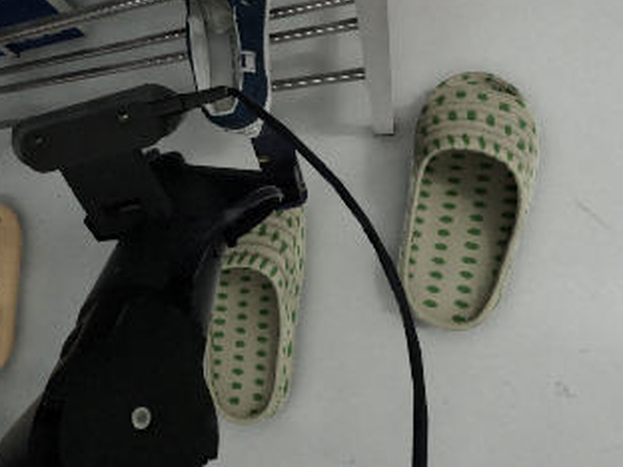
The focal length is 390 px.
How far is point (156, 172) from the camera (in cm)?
22.9
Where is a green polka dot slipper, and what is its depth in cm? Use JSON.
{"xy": [468, 268], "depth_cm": 34.2}
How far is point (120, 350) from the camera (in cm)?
12.7
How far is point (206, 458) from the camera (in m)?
0.126
